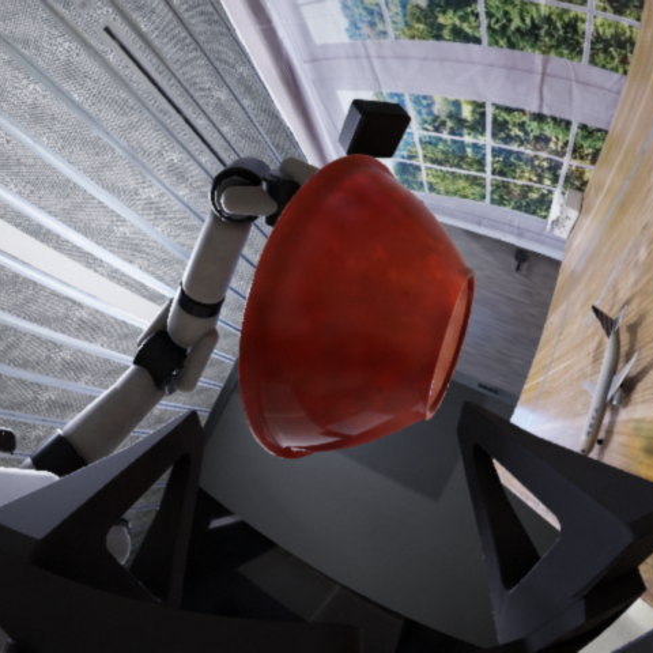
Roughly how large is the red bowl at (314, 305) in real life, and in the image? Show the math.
Physical size: about 12.4 cm
Opposite edges: (315, 451), (397, 179)
Size in the image = sqrt((397 - 315)^2 + (451 - 179)^2) = 284 px
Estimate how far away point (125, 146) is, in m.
1.174
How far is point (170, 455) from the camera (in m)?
0.090
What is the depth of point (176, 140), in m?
1.382
